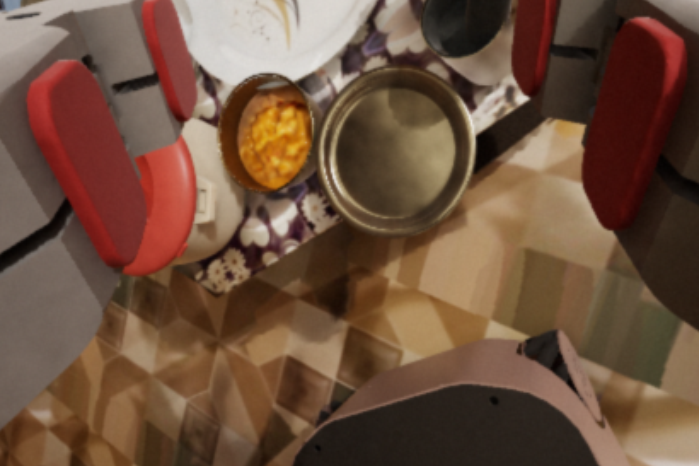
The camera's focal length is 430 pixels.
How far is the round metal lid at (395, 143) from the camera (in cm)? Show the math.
Actual span ≈ 15.0 cm
Endpoints: (395, 65), (395, 238)
Apparent span = 238 − 65 = 173 px
Distance from the camera = focal length × actual span / apparent span = 430 × 15.0 / 173 = 37.3 cm
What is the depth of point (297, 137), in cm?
44.4
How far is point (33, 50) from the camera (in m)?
0.059
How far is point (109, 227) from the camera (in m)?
0.064
